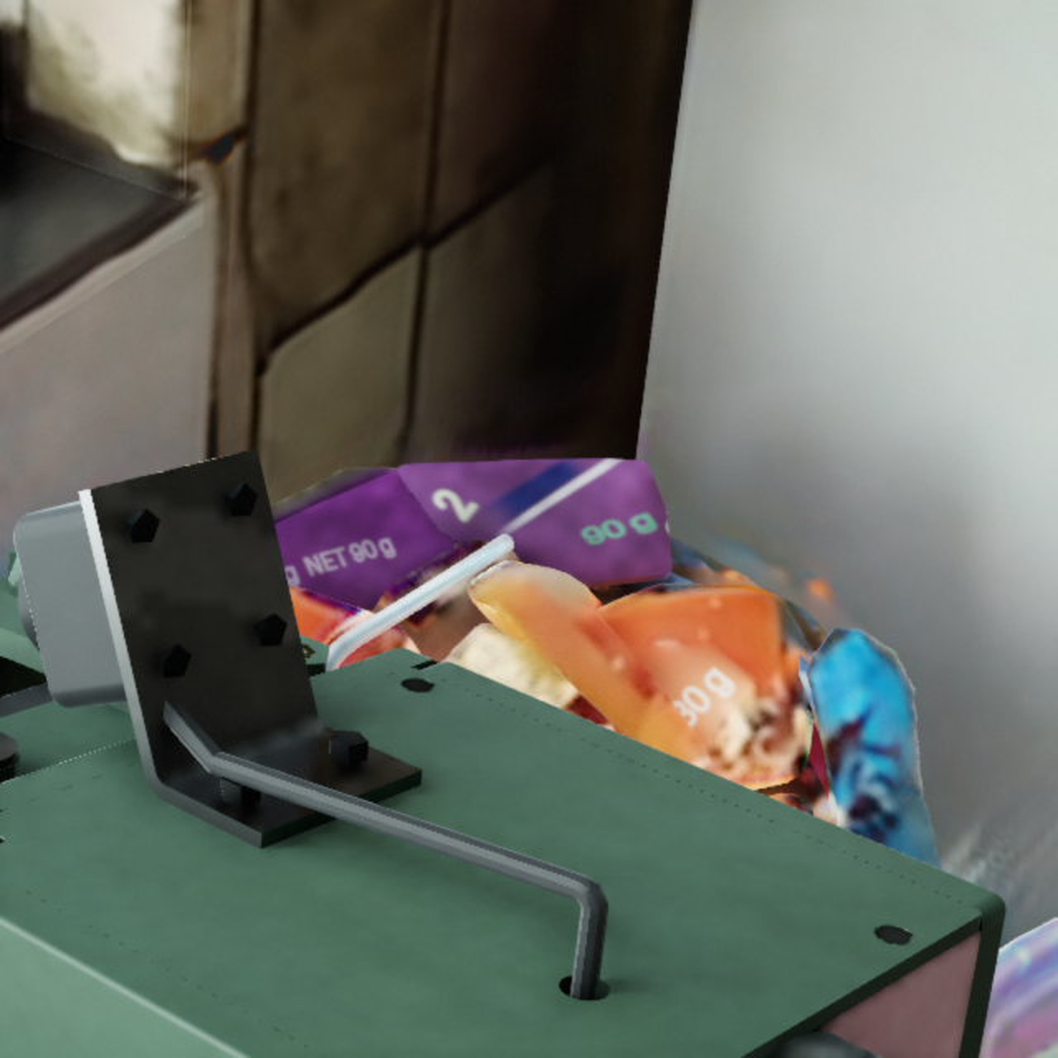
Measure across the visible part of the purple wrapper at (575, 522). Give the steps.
Actual span ~ 5.9 cm
Opposite edges: (436, 526), (667, 521)
Span in the image = sqrt((667 - 436)**2 + (526 - 521)**2) = 231 px
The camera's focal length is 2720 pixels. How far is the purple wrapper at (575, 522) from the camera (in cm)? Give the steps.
Depth = focal length * actual span / span in the image = 2720 * 5.9 / 231 = 69.5 cm
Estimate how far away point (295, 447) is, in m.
0.767
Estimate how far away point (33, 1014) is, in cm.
28.2
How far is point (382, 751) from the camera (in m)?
0.331
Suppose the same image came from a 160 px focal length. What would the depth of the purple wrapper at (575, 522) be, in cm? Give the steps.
Depth = focal length * actual span / span in the image = 160 * 5.9 / 231 = 4.1 cm
